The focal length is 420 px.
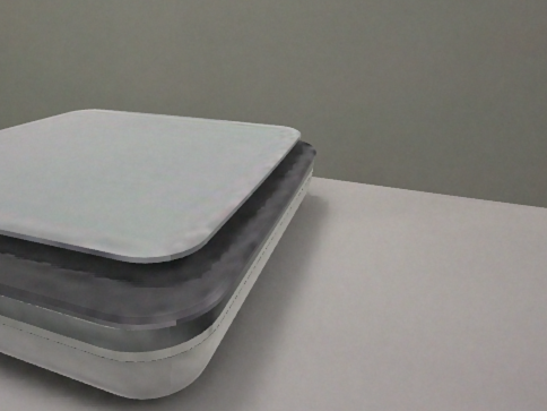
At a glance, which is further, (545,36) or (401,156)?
(401,156)

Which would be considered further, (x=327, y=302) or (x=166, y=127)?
(x=166, y=127)

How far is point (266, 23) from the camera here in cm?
83.7

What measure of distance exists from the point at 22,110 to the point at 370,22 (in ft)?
3.09

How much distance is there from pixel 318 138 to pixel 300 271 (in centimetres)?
80.0

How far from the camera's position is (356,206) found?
166 mm

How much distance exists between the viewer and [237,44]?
86.8 centimetres

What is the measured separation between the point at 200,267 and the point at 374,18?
0.82m

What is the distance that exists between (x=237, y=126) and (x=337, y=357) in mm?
98

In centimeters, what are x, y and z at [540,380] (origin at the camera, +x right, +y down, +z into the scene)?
(5.2, 3.4, 9.2)

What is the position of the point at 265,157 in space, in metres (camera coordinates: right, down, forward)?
(-0.003, -0.014, 0.125)

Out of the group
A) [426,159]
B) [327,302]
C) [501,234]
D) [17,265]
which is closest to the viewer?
[17,265]

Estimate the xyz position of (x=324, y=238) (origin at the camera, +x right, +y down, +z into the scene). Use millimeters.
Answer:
(16, 11, 140)

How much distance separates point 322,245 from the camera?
0.14 m

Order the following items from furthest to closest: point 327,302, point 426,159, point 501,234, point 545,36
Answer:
point 426,159 → point 545,36 → point 501,234 → point 327,302

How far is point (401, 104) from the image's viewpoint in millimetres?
833

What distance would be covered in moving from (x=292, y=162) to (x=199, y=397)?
0.273 feet

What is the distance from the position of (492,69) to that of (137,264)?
0.84 meters

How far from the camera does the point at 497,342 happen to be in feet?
0.33

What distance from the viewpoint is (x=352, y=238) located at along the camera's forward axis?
142 mm

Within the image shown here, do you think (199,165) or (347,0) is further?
(347,0)

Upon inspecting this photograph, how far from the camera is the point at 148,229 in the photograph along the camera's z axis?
79mm

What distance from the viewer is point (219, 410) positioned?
0.08 meters
